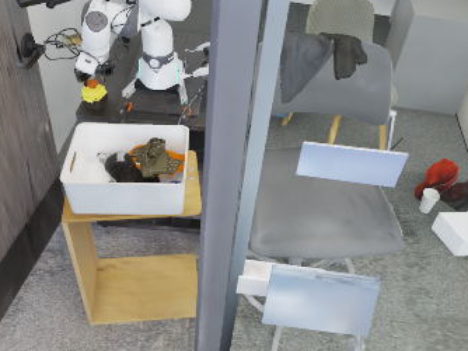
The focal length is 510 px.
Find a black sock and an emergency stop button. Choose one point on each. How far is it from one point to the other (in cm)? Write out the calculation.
Black sock: at (117, 164), depth ≈ 179.0 cm
Emergency stop button: at (93, 91), depth ≈ 190.3 cm
Offset in the image plane ≈ 29.6 cm
Depth offset = 190.3 - 179.0 = 11.3 cm
Distance = √(offset in the image plane² + depth offset²) = √(29.6² + 11.3²) = 31.7 cm
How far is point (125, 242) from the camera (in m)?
2.452
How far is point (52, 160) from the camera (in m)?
2.261
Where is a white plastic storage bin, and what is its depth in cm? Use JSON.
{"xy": [95, 190], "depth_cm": 160.8}
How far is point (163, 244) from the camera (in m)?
2.464
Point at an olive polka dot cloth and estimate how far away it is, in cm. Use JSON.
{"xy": [147, 164], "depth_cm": 172.6}
